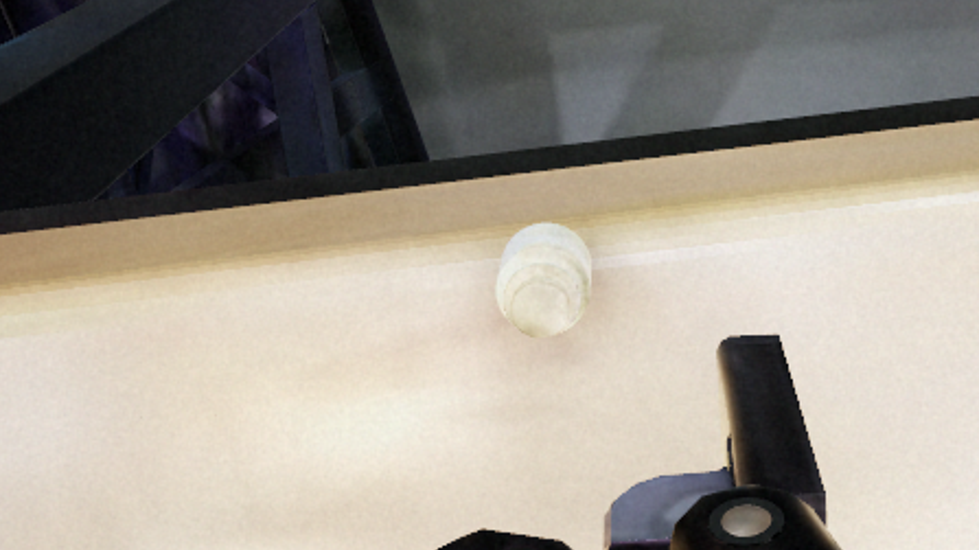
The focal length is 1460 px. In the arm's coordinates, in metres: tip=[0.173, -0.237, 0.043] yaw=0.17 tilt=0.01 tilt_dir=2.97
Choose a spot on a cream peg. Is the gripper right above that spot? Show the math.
Cream peg: at (557, 264)
Where the gripper would land: (845, 221)
Offset right in the image ≈ -0.045 m
Offset up in the image ≈ 0.001 m
Image right, in the arm's axes = (cos(yaw), sin(yaw)) = (cos(0.17), sin(0.17)) = (0.986, 0.169)
Image up, in the arm's axes = (-sin(yaw), cos(yaw)) = (-0.169, 0.986)
Move = offset right * image right + offset up * image up = -0.045 * (0.986, 0.169) + 0.001 * (-0.169, 0.986) = (-0.045, -0.007) m
New position = tip + move = (0.173, -0.237) + (-0.045, -0.007) = (0.128, -0.244) m
Length of the move = sqrt((-0.045)^2 + (-0.007)^2) = 0.046 m
Lined up (within 0.02 m)? 0.046 >= 0.02, so no
